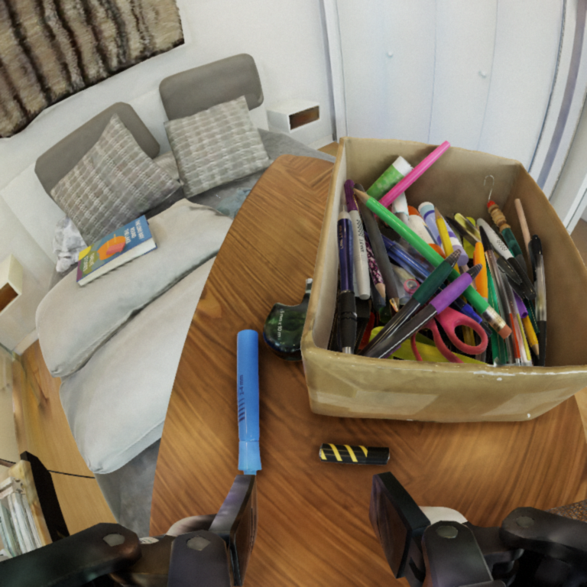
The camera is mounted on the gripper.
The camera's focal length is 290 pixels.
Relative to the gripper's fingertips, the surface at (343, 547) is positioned 2.7 centimeters right, 9.4 centimeters down and 7.4 centimeters forward.
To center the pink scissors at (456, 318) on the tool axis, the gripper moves 10.4 centimeters right and 6.9 centimeters up.
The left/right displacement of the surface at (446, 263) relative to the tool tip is 9.9 centimeters right.
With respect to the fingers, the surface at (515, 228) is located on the right.
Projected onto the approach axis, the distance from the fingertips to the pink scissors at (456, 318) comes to 8.1 centimeters.
